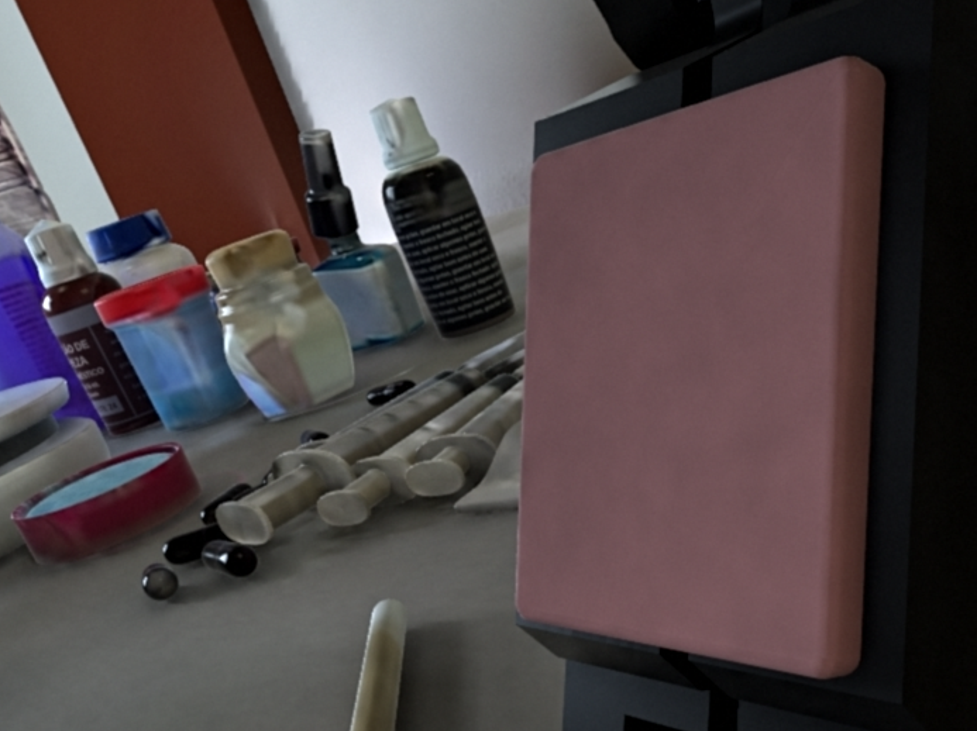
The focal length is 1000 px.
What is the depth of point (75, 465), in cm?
33.1
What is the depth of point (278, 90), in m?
1.327
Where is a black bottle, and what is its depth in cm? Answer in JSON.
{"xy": [422, 209], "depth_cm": 38.6}
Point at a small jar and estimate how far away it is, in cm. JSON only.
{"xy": [193, 375], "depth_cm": 40.3}
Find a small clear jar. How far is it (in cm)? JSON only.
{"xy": [285, 317], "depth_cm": 35.8}
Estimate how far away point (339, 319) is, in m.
0.373
